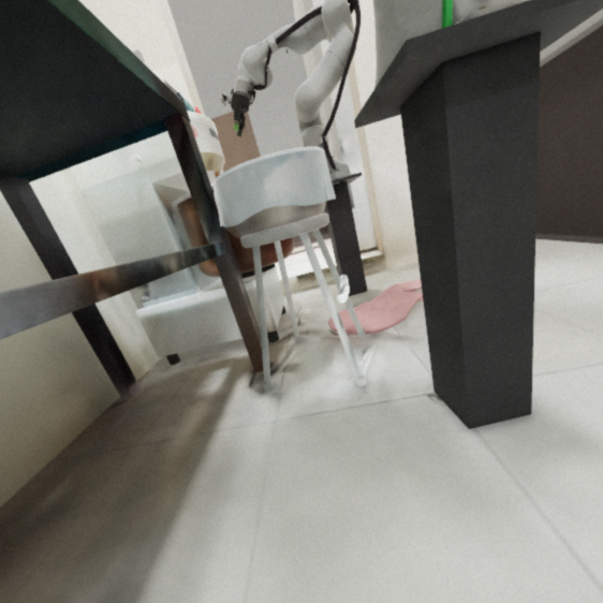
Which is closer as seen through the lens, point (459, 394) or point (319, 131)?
point (459, 394)

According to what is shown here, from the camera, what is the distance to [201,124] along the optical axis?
93.3cm

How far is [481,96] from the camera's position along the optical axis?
0.326 metres

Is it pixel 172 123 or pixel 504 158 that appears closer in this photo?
pixel 504 158

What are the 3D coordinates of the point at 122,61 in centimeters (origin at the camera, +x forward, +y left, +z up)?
(44.0, 31.0, 41.0)

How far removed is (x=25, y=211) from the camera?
2.371 ft

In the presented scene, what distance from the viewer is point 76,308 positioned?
0.247 metres

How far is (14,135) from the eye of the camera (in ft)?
1.877

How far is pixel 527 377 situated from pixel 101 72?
94.9 centimetres

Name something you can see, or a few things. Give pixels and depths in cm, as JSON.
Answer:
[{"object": "stool", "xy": [246, 239], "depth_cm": 65.4}, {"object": "table", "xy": [84, 102], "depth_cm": 54.1}, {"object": "pink cloth", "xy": [395, 296], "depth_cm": 115.1}]

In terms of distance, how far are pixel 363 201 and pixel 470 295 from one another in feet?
4.979

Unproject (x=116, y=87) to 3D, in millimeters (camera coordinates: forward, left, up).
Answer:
(529, 387, 442)

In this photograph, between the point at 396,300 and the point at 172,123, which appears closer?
the point at 172,123

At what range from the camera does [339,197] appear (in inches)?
49.02

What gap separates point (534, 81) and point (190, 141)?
68.4cm

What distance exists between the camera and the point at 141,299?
1.065 meters

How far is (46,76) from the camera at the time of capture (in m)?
0.451

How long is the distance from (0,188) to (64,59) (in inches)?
21.43
